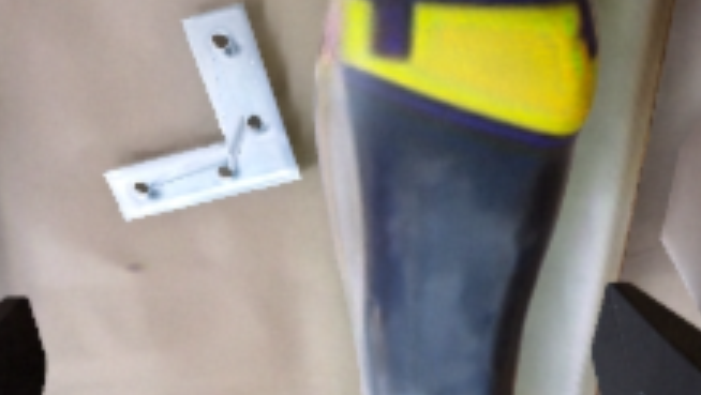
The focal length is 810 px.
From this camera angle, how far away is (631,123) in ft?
0.52

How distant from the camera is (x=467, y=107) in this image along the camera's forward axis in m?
0.13

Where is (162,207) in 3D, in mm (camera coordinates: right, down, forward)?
(-40, 2, 170)

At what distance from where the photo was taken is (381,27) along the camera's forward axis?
12.9cm

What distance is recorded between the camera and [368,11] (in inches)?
5.05

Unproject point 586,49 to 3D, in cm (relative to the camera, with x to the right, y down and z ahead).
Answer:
(3.7, -2.4, 12.9)

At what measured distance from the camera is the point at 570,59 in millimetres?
128

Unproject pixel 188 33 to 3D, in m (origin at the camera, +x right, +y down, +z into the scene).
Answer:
(-0.031, -0.031, 0.150)

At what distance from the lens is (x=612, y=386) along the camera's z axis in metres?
0.11

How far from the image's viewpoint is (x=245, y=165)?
165 millimetres

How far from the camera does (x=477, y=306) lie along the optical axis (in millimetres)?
165

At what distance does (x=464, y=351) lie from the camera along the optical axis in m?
0.17
